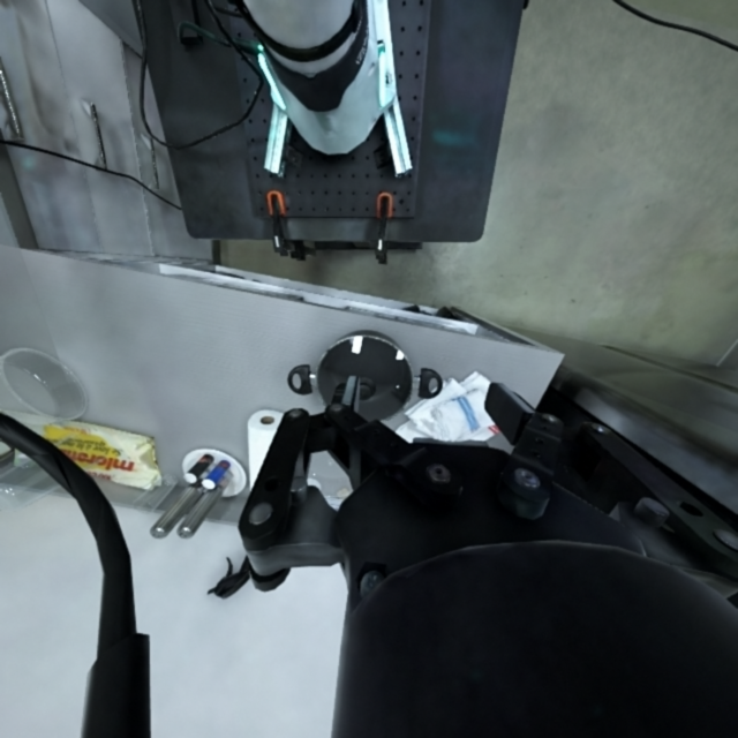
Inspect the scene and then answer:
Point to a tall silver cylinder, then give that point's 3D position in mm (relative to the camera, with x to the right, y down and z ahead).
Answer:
(196, 514), at (-519, 439, 706)

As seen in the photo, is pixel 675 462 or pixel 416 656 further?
pixel 675 462

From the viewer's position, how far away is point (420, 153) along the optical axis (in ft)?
1.358

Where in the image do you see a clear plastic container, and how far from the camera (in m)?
(49, 386), 0.690 m

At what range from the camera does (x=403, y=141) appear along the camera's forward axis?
381 mm

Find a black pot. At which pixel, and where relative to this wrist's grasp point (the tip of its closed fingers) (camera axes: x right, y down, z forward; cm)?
(420, 385), offset (9.2, 3.2, 41.5)

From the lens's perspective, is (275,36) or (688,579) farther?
(275,36)

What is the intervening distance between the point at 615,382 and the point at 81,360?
61.41 inches

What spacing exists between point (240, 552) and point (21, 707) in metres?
0.409

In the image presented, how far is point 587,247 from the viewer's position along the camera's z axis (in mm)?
1329

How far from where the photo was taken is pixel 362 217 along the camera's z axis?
17.67 inches

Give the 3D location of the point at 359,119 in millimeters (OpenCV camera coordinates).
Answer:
(-14, -355, 334)

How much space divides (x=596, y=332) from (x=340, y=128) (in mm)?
1910

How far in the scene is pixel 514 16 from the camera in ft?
1.144

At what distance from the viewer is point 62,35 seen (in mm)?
630

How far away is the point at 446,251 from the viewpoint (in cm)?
137.0

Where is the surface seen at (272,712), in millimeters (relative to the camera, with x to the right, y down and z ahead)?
(-210, 747, 511)

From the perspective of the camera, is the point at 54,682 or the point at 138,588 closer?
the point at 54,682

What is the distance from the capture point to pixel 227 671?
54.8 centimetres

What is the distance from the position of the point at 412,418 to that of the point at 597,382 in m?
0.503
